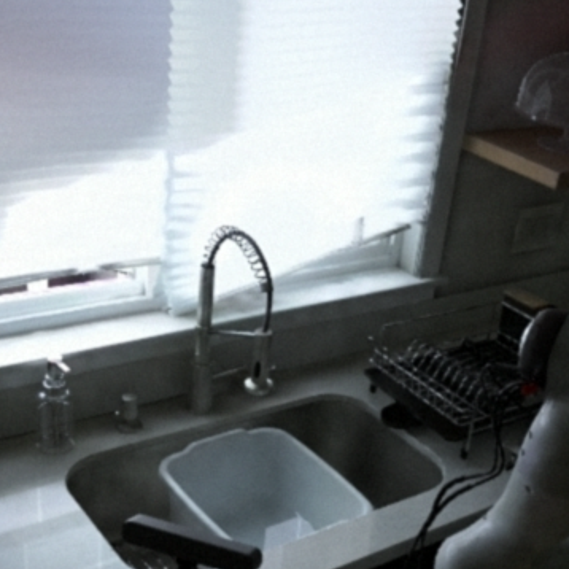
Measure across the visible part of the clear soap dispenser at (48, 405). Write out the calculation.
Physical span ≈ 6.7 cm
Edge pixels: (35, 405), (73, 405)
Span in pixels = 73 - 35 = 38 px
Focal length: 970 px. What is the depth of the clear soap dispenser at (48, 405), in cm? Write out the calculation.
Depth = focal length · physical span / span in pixels = 970 · 6.7 / 38 = 171.0 cm
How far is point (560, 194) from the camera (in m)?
2.605
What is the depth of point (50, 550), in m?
1.620
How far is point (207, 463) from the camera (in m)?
2.029
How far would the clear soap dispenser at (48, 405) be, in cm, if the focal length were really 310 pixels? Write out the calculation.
Depth = focal length · physical span / span in pixels = 310 · 6.7 / 38 = 54.7 cm
